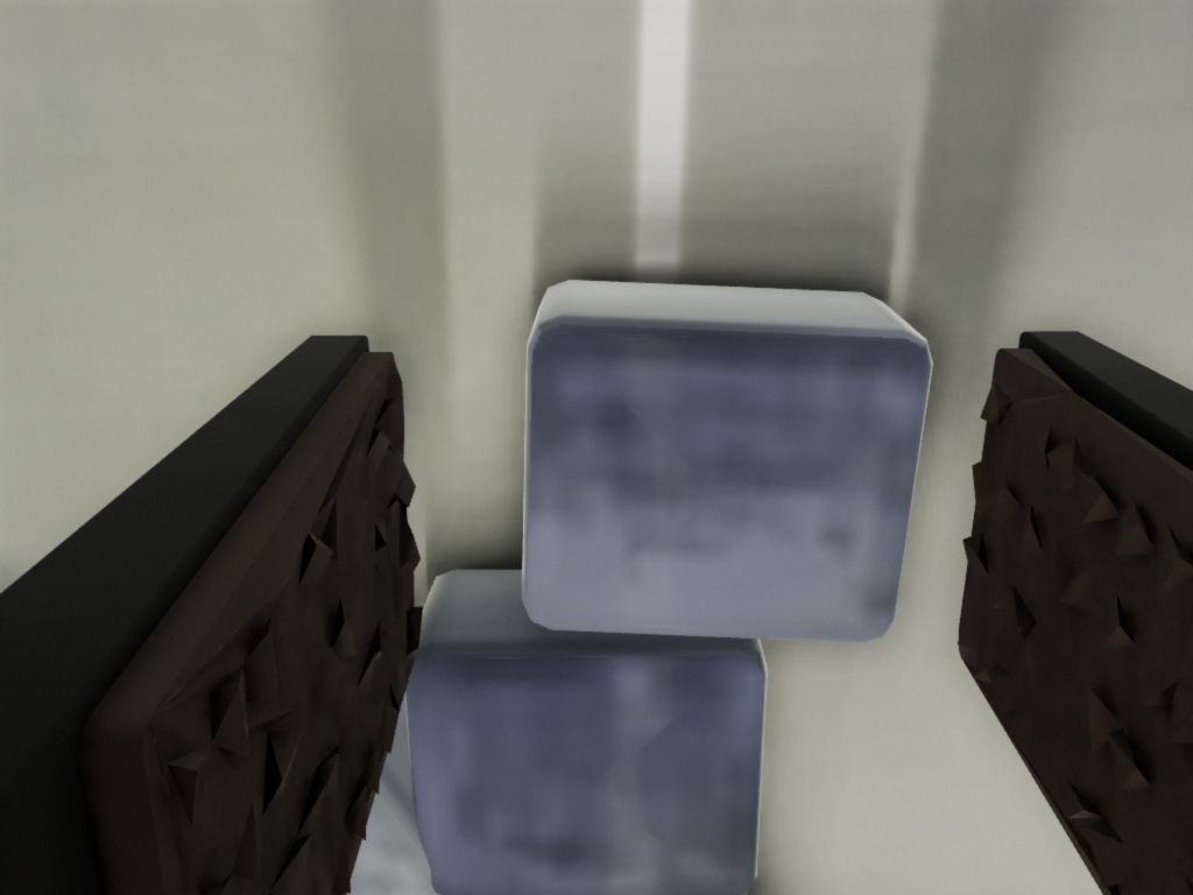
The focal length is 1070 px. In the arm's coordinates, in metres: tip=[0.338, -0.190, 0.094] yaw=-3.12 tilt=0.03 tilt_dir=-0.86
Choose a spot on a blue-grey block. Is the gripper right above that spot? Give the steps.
Blue-grey block: at (810, 479)
Spot straight below the gripper: (686, 475)
Error right in the picture ≈ 0.009 m
Error up in the picture ≈ 0.000 m
Picture right, in the arm's axes = (cos(yaw), sin(yaw)) = (cos(-3.12), sin(-3.12)) = (-1.000, -0.022)
Picture up, in the arm's axes = (-sin(yaw), cos(yaw)) = (0.022, -1.000)
Move = error right × picture right + error up × picture up = 0.009 × (-1.000, -0.022) + 0.000 × (0.022, -1.000) = (-0.009, 0.000) m
Goal = tip + move = (0.338, -0.190) + (-0.009, 0.000) = (0.329, -0.190) m
Distance to move = √((-0.009)² + 0.000²) = 0.009 m
Lined up (within 0.02 m)? 0.009 < 0.02, so yes
